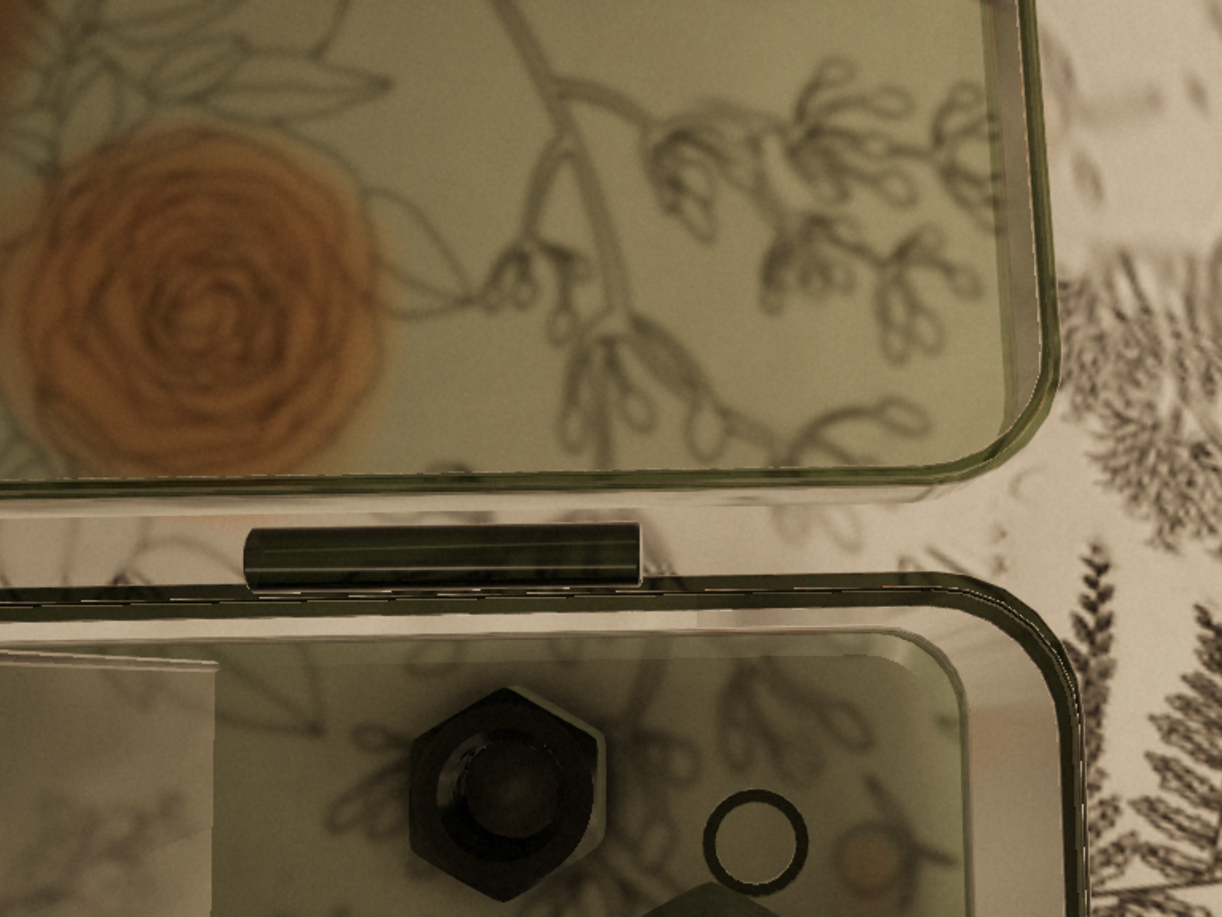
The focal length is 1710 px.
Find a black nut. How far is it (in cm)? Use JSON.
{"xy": [433, 771], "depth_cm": 15.9}
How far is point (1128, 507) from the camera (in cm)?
17.6
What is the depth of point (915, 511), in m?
0.176
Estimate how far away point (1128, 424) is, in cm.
17.7
